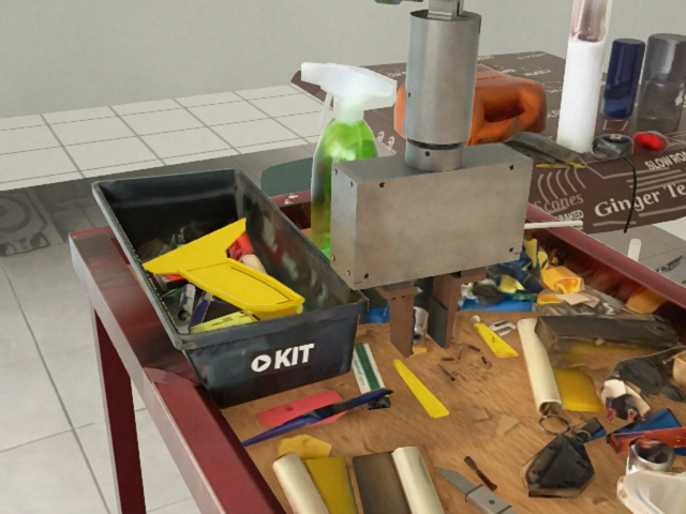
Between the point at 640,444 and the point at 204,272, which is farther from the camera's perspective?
the point at 204,272

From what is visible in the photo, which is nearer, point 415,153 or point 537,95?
point 415,153

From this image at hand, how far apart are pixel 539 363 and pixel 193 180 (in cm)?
41.2

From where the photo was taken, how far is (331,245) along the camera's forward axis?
61.3 cm

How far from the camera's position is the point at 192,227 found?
0.870 metres

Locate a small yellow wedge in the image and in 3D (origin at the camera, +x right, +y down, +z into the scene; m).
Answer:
(436,408), at (0.075, 0.122, 0.659)

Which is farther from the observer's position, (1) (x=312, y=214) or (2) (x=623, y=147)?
(2) (x=623, y=147)

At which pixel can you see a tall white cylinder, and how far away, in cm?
(577, 63), 145.5 cm

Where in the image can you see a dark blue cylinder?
(620, 72)

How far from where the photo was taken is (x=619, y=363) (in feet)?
2.322

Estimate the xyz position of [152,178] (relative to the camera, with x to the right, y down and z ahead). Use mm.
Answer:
(-200, -83, 860)

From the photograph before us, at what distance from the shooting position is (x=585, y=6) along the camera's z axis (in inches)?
55.83

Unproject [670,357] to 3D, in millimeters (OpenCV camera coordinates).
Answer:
(287, 88, 718)

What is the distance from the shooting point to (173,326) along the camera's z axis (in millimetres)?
606

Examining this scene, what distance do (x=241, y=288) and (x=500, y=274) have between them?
0.260m

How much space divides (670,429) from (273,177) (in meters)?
1.903

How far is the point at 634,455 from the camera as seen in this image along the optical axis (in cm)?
58.0

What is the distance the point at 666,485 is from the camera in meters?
0.510

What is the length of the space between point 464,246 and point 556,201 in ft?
2.897

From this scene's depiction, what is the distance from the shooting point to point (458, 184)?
0.587 m
